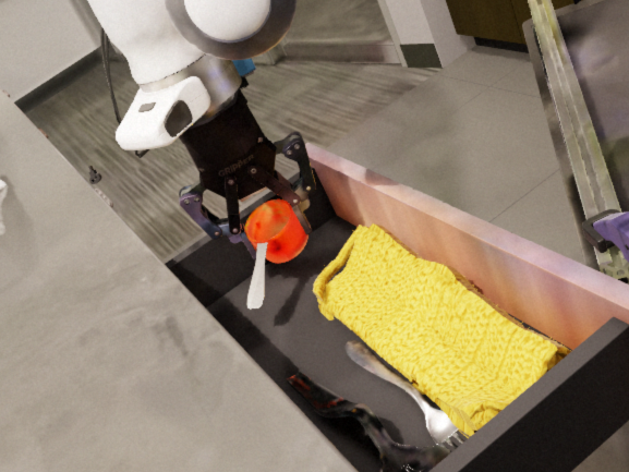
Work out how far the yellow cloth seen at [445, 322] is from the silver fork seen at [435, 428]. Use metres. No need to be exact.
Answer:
0.10 m
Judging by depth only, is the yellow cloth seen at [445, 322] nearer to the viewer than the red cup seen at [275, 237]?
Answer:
Yep
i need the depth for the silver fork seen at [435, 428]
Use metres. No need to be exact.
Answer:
0.60 m
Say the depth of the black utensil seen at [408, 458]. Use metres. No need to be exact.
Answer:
0.58 m
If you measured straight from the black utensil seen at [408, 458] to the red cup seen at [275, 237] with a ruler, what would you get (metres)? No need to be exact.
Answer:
0.29 m
